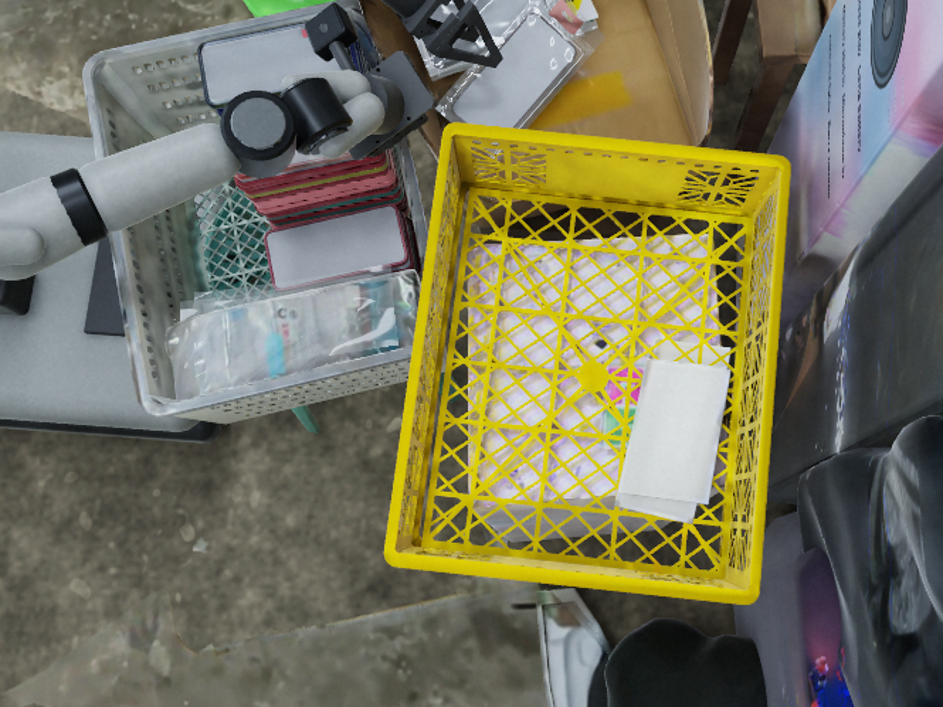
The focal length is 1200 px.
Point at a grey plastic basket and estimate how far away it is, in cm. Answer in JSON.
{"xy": [173, 252], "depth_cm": 143.3}
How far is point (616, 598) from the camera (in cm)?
199.7
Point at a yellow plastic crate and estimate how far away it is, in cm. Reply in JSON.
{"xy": [569, 179], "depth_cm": 116.8}
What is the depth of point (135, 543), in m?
2.003
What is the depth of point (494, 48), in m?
1.298
